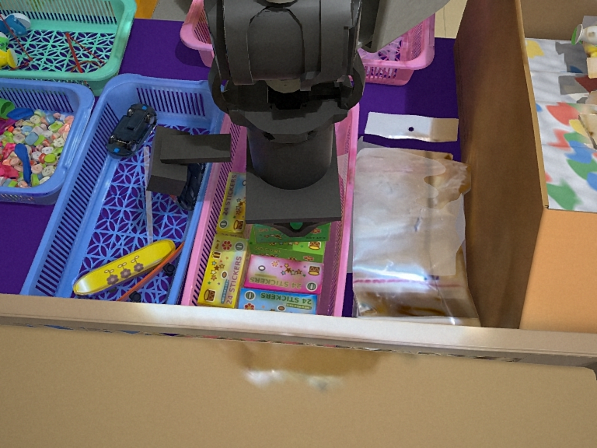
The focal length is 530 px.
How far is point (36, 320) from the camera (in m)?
0.35
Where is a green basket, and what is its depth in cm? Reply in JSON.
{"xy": [123, 12], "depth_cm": 59.9}
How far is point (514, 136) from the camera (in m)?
0.38
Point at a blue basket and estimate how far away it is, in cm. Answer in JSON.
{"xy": [78, 97], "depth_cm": 54.4}
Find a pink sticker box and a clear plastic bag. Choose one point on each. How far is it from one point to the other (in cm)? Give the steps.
Pink sticker box: at (262, 272), depth ≈ 45.6 cm
Clear plastic bag: at (412, 278), depth ≈ 44.9 cm
Offset across the image ≈ 12.9 cm
Depth offset = 45.6 − 44.9 = 0.7 cm
Straight-line distance = √(offset across the image² + depth offset²) = √(12.9² + 0.7²) = 12.9 cm
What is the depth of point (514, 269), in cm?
35.8
